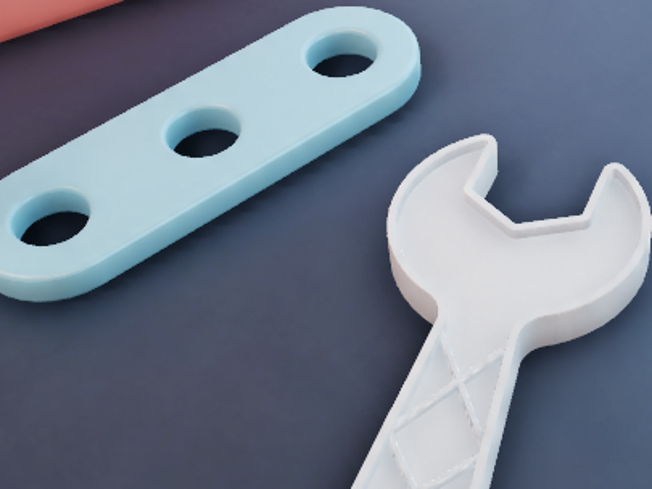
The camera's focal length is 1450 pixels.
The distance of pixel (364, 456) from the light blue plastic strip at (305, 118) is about seventy-nine millimetres.
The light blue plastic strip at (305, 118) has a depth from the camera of two hundred ninety-two millimetres.
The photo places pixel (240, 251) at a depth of two hundred eighty millimetres.
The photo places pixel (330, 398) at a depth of two hundred fifty-three millimetres.
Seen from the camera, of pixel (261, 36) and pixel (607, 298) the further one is pixel (261, 36).
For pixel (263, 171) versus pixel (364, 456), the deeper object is pixel (263, 171).
